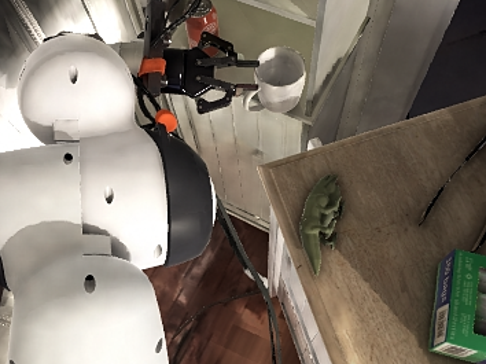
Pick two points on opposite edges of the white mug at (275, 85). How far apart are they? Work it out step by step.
Physical size ≈ 12.1 cm
Opposite edges: (267, 109), (289, 46)
Size in pixels = sqrt((289 - 267)^2 + (109 - 46)^2) = 67 px
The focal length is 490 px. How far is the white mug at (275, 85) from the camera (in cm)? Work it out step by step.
Distance from the camera = focal length * physical size / size in pixels = 490 * 12.1 / 67 = 88.5 cm
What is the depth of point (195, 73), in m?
0.810
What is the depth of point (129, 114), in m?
0.419
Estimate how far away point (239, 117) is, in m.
1.109
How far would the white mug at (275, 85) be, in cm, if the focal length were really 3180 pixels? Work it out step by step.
Distance from the camera = focal length * physical size / size in pixels = 3180 * 12.1 / 67 = 574.3 cm
